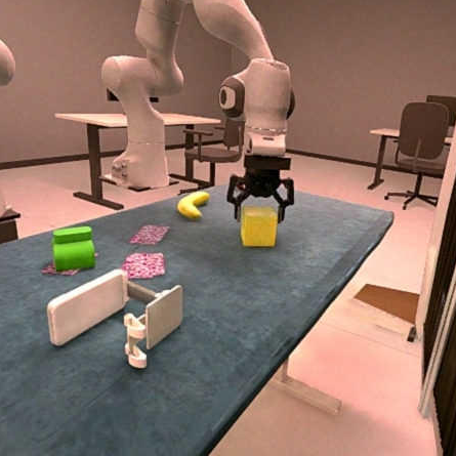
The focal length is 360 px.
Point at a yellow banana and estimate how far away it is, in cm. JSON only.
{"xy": [200, 198], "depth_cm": 101.3}
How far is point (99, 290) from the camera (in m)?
0.487
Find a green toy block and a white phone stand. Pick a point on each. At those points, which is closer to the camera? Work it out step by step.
Green toy block: at (69, 249), depth ~ 62.2 cm
White phone stand: at (107, 300), depth ~ 50.3 cm
Depths: 50.3 < 62.2
Closer: white phone stand
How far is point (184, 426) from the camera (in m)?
0.360
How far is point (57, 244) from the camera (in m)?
0.632
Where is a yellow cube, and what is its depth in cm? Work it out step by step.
Position in the image: (265, 217)
Edge pixels: (257, 245), (260, 207)
Size in the image = sqrt((260 - 257)**2 + (245 - 207)**2) = 38 px
Actual size ~ 8.9 cm
Depth = focal length * actual size / size in the image = 360 * 8.9 / 38 = 84.3 cm
